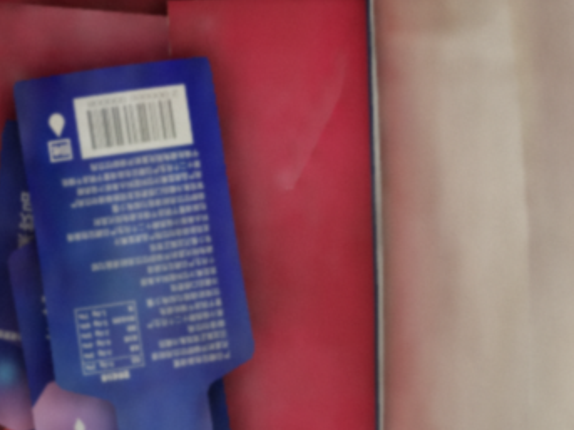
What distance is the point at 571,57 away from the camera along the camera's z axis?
27.8cm

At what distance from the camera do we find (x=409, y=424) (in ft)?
1.390

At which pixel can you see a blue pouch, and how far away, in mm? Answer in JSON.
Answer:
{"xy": [141, 328], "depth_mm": 396}

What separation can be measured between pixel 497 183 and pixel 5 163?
17.0cm

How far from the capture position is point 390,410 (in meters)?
0.444

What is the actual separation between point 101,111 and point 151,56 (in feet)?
0.117

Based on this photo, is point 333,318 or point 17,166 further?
point 333,318

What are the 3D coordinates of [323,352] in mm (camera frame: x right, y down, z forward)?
(13, 50, 441)

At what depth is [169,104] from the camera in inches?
15.56

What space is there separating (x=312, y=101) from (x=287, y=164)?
0.080 feet

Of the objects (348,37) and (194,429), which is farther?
(348,37)

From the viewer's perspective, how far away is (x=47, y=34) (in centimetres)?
41.3

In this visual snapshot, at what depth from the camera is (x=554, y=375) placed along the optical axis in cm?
30.7

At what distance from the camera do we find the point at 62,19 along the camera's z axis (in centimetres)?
41.3

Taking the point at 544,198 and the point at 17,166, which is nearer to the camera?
the point at 544,198

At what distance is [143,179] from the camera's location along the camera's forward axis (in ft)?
1.288

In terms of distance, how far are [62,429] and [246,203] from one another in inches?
3.90

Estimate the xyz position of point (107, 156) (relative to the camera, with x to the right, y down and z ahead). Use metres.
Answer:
(-0.058, -0.019, 0.391)
